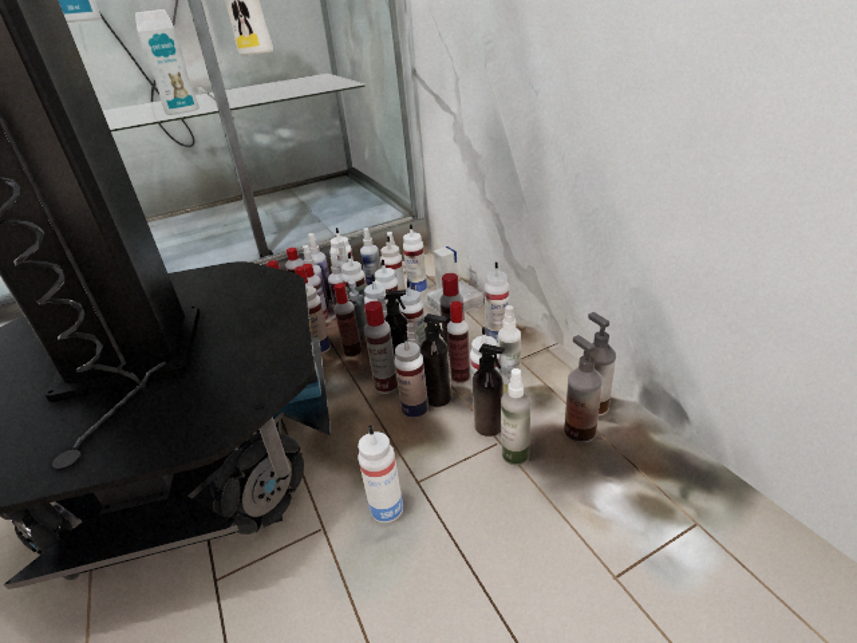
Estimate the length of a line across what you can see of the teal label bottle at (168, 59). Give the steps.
Real size ≈ 7.2 cm
Edges: (150, 66), (183, 55)
Size in the image = √((183 - 150)² + (66 - 55)²) = 35 px
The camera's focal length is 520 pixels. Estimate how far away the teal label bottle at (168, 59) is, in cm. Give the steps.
Depth = focal length · real size / size in the image = 520 · 7.2 / 35 = 107.0 cm
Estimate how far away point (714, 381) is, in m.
0.79
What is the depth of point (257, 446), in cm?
73.1
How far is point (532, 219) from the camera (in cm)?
106.8
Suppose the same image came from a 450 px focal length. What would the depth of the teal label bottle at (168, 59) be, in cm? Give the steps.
Depth = focal length · real size / size in the image = 450 · 7.2 / 35 = 92.6 cm
